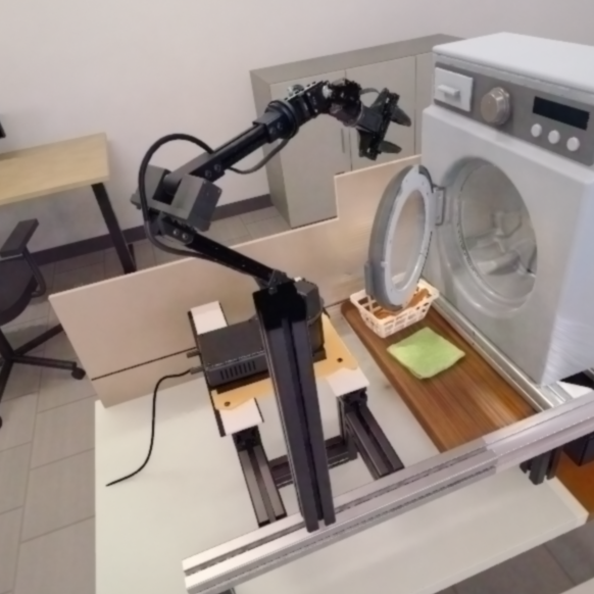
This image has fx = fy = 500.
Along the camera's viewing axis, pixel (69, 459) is 193.9 centimeters out.
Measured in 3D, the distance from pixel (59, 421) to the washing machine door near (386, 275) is 183.5 centimeters.
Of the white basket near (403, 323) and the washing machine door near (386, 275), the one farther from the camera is the white basket.
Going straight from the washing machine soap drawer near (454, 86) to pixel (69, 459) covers 186.8 centimeters.
